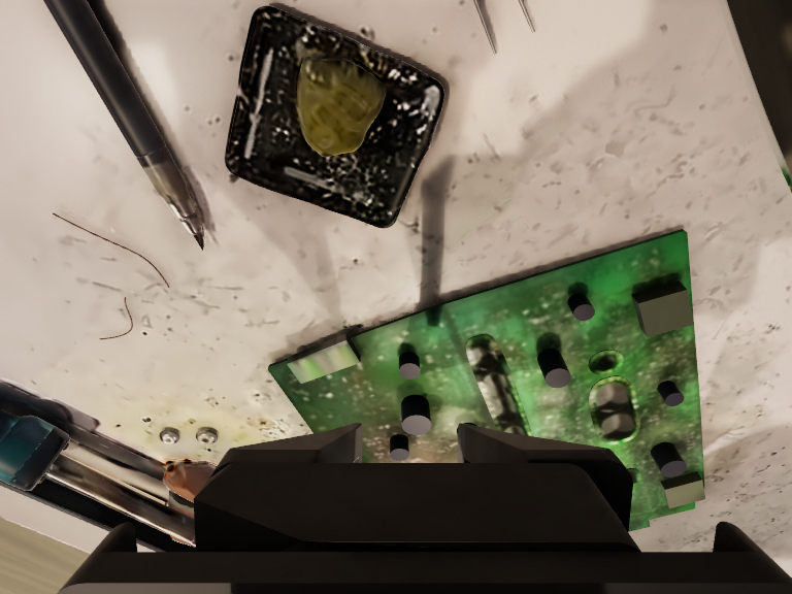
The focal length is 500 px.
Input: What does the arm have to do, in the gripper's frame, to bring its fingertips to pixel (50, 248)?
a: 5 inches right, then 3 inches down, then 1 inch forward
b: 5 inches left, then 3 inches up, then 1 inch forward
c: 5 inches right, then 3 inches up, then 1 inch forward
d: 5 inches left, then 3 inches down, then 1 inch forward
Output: b
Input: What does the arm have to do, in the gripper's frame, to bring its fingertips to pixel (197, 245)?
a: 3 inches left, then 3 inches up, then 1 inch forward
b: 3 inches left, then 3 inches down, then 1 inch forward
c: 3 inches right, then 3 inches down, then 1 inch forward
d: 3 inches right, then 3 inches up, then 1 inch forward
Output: a
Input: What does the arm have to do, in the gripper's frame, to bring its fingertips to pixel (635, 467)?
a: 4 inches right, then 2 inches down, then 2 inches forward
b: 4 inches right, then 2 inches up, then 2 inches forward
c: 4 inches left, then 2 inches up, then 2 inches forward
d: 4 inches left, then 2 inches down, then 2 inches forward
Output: a
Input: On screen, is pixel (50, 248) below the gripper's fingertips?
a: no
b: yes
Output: a
